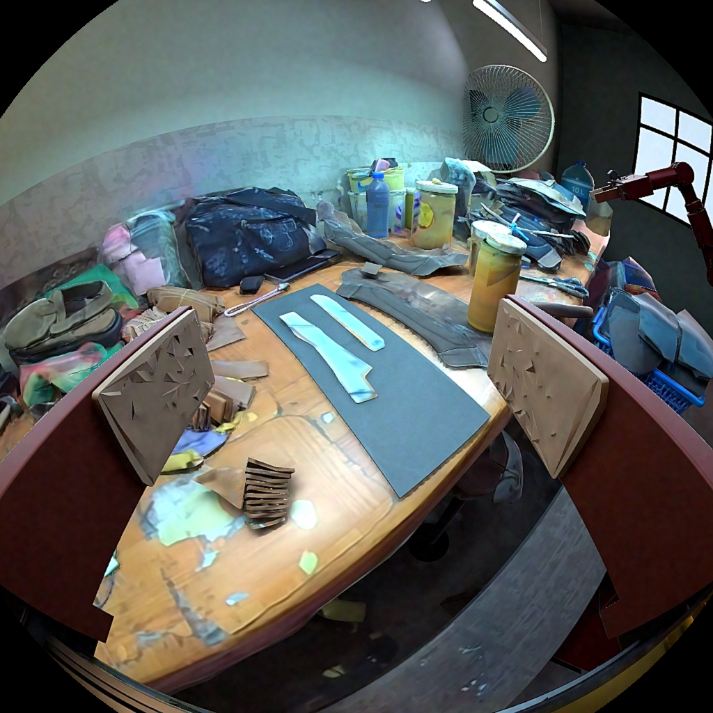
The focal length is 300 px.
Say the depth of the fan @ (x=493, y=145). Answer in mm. 998 mm
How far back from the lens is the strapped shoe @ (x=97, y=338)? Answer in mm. 341 mm
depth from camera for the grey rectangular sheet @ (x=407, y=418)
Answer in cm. 29.8 cm
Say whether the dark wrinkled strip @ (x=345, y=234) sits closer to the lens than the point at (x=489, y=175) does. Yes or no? yes
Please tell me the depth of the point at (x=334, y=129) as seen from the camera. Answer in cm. 67.9 cm
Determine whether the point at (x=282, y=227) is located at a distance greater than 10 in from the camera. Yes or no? yes
